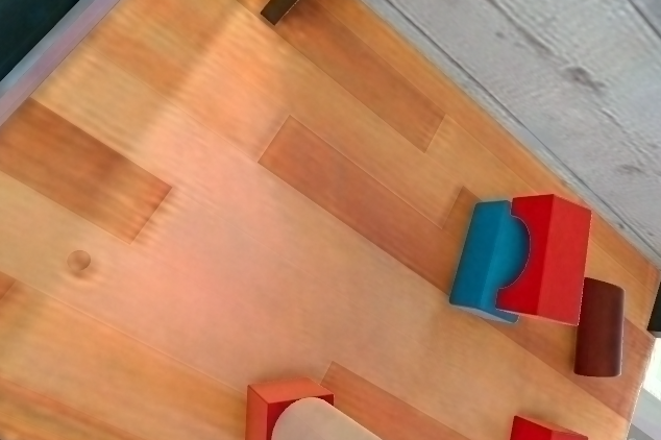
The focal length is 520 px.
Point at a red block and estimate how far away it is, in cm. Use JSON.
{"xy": [540, 292], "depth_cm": 24.9}
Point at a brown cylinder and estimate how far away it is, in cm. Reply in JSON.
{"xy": [589, 333], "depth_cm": 32.1}
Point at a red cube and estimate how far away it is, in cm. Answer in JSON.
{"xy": [273, 396], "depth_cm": 21.6}
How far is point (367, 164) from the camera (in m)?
0.278
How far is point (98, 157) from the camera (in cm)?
21.5
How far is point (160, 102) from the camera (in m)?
0.229
